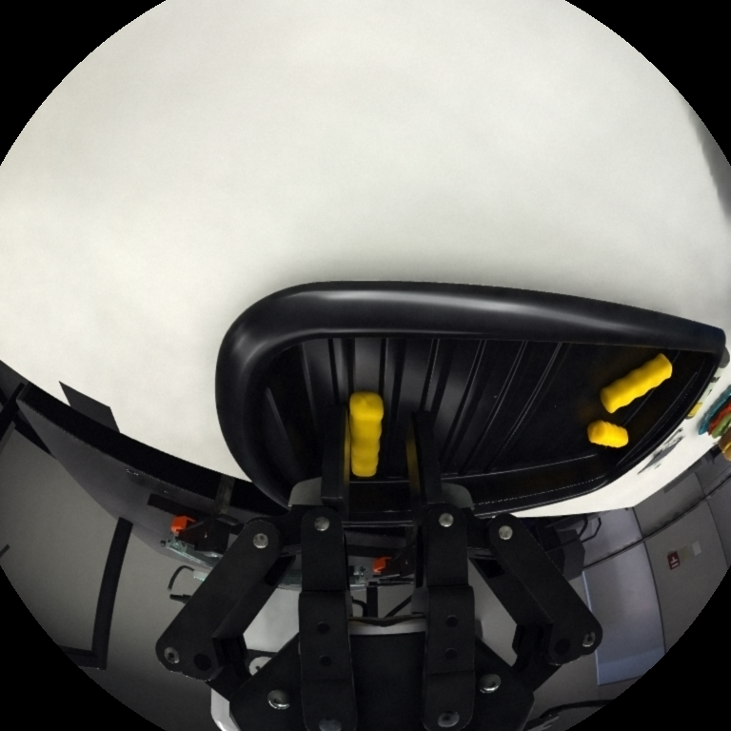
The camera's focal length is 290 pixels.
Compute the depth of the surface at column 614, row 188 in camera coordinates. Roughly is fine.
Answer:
5 centimeters
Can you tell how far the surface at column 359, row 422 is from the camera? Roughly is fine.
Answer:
10 centimeters
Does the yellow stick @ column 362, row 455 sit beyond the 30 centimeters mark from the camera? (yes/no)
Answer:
no
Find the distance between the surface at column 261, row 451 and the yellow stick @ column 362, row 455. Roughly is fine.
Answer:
4 centimeters
